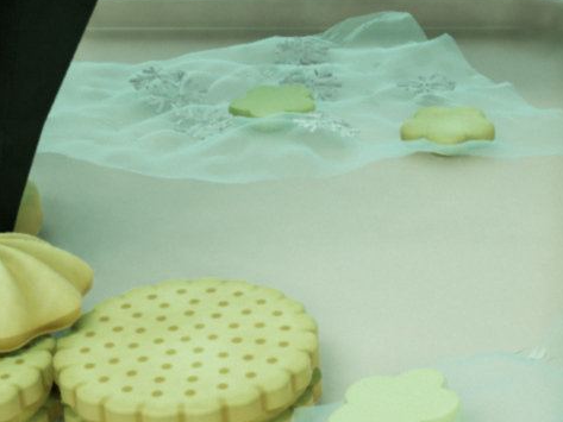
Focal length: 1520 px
Work out how much farther the small flower shaped cookie at (x=469, y=119) lies from the camera than the round cookie at (x=126, y=358) does. [mm]
=> 99 millimeters
Depth estimate for the clear wrapper at (x=342, y=76), please. [mm]
=> 391 millimeters
Is point (x=241, y=257) further back in the scene than point (x=200, y=388)?
=> yes
Length of the straight line joining point (x=158, y=367) and the round cookie at (x=126, y=358)? [mm]
=> 7 millimeters
How far back from the lens is point (x=367, y=291)? [mm]
=> 295 millimeters
